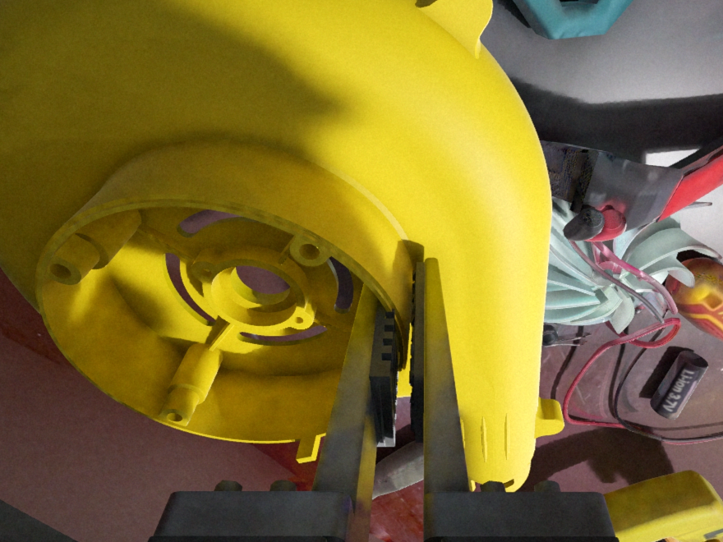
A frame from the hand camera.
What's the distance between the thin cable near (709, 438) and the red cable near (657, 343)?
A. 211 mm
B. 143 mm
B
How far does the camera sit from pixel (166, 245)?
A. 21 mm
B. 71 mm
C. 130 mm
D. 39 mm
C
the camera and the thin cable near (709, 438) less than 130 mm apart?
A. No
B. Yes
A
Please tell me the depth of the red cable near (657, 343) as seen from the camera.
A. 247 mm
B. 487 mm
A
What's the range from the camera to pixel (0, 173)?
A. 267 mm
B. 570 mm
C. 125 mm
C
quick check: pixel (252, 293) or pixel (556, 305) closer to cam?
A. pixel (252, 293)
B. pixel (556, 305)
A
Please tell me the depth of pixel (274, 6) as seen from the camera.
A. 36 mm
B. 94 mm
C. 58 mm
B
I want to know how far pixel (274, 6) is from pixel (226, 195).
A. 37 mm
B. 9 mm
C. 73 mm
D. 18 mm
A
